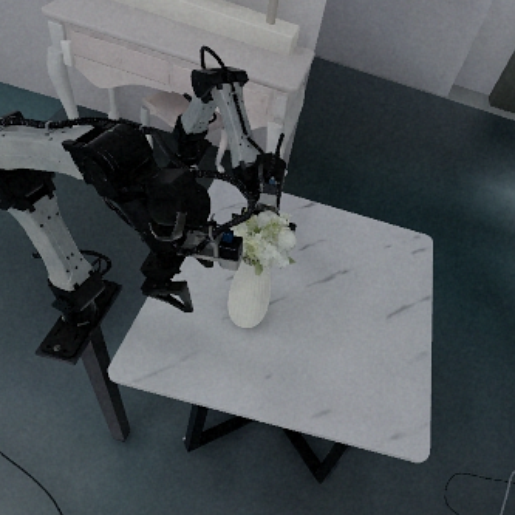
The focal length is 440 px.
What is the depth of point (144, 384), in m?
0.926
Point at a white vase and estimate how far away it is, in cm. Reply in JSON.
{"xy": [248, 285], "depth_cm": 93.8}
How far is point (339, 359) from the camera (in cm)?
106.6
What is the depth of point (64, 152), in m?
0.558
